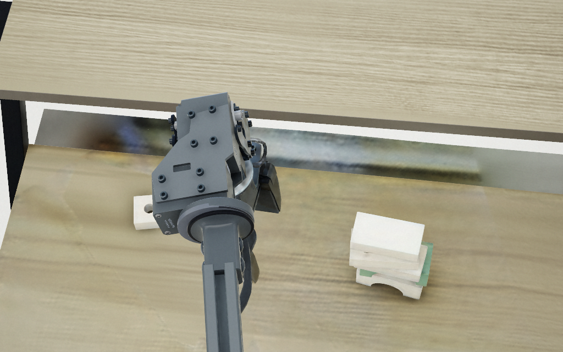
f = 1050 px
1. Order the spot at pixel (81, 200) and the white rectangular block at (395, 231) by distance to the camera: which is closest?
The white rectangular block at (395, 231).
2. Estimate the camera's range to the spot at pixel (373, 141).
1.055 metres.
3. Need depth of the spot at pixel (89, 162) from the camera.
1.053 metres.
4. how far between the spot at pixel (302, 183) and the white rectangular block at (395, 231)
0.164 metres.
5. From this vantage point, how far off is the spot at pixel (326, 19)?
0.958 metres.
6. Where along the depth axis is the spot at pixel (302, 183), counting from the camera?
1.032 metres.
